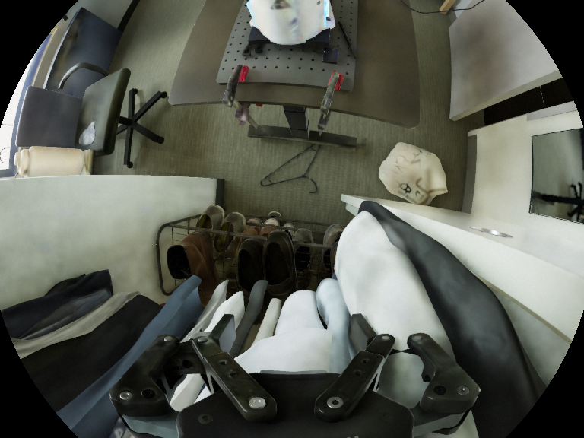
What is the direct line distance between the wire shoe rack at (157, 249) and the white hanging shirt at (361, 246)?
68.3 cm or so.
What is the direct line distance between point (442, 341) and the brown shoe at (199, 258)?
59.6 cm or so.
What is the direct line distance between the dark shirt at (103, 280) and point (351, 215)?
112.7 cm or so.
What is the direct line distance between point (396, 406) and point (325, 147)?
115.8 cm or so.
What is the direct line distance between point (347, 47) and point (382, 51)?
8.6 cm or so.
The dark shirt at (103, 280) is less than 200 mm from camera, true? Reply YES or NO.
NO
